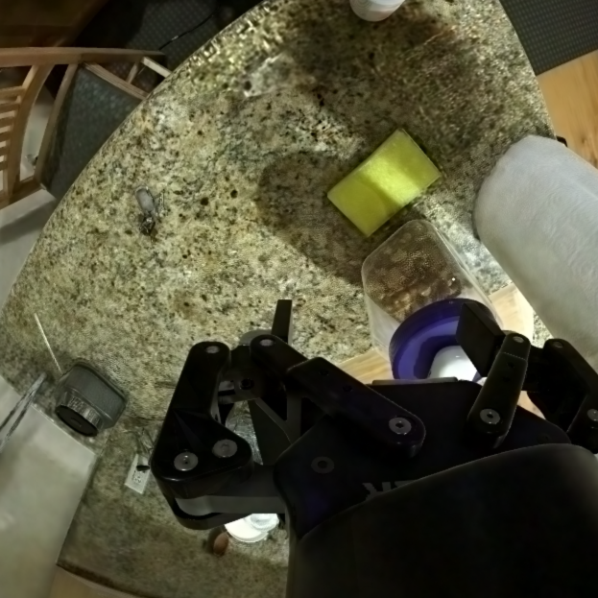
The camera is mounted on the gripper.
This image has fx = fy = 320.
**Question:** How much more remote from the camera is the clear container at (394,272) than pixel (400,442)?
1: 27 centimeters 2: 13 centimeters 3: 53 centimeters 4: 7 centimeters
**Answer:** 1

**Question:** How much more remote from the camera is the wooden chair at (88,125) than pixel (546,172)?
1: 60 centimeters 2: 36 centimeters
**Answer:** 2

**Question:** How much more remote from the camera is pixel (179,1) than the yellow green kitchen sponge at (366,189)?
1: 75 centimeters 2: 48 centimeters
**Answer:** 2

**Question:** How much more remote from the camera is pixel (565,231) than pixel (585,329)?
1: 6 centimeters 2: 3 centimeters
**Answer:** 2

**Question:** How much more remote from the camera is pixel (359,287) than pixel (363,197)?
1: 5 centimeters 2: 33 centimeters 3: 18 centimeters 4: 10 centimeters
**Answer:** 4

